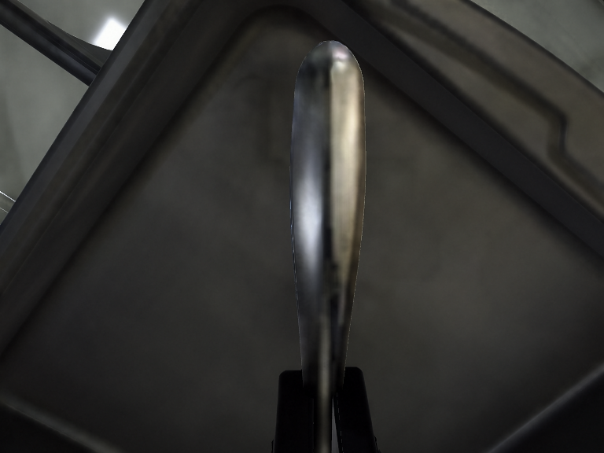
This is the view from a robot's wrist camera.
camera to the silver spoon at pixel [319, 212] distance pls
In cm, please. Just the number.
10.9
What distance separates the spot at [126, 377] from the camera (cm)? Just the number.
22.7
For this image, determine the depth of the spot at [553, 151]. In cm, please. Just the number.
13.9
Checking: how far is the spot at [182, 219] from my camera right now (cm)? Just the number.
19.7
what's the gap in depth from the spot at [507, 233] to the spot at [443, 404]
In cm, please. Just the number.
3.5
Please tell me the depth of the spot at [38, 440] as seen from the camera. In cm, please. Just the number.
23.1
